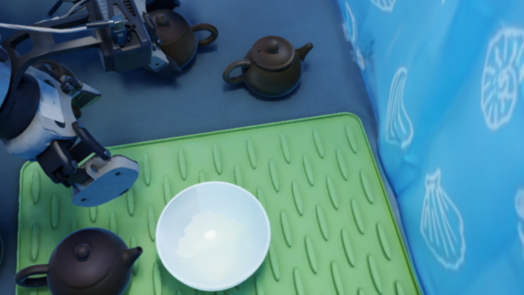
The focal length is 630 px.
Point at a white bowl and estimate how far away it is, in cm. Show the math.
Location: (215, 236)
Endpoints: (173, 275), (253, 195)
Apparent size = sqrt((253 - 173)^2 + (275 - 195)^2) = 113 px
True size: about 11.1 cm
Distance = focal length * true size / apparent size = 630 * 11.1 / 113 = 61.9 cm
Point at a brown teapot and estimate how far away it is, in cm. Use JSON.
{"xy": [178, 47], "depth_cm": 77.7}
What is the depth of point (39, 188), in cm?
70.2
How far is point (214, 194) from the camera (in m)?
0.66
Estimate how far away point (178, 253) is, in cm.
64.4
